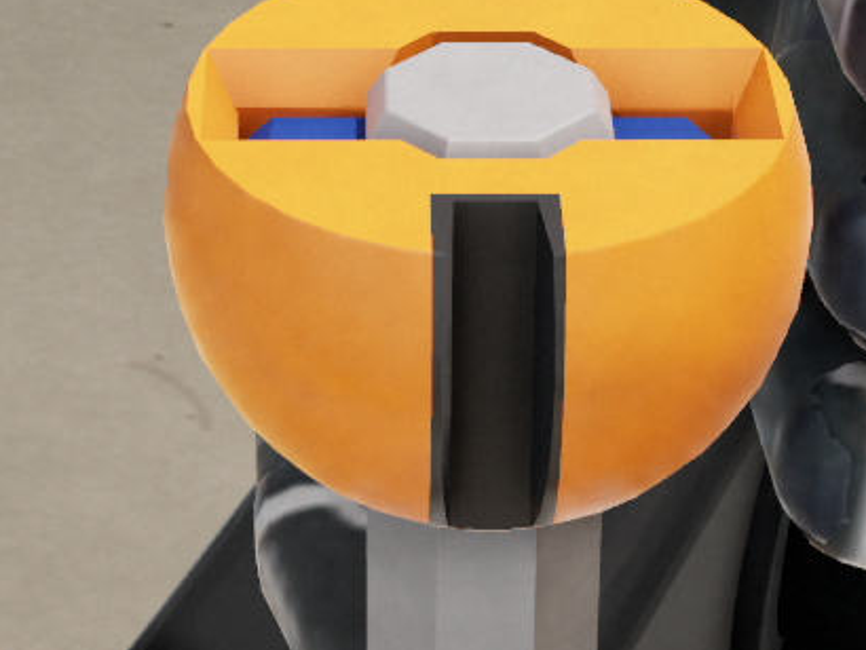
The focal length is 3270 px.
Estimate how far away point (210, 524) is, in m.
1.612
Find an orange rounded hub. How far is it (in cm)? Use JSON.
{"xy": [554, 307], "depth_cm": 22.0}
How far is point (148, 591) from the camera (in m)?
1.562
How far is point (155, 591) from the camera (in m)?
1.562
